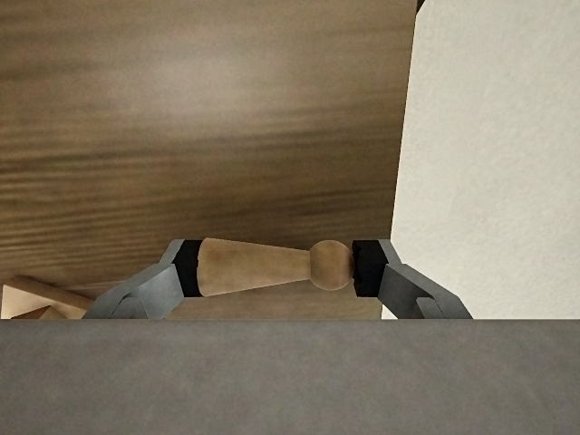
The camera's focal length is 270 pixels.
How much farther forward along the gripper's pointing direction is the flat square wooden block than the fingertips, in mm?
13 mm
What translation, sideways and vertical only, points the jaws at the flat square wooden block?
Options: left by 149 mm, down by 41 mm | left by 149 mm, up by 41 mm | right by 149 mm, up by 41 mm | right by 149 mm, down by 41 mm
left by 149 mm, down by 41 mm
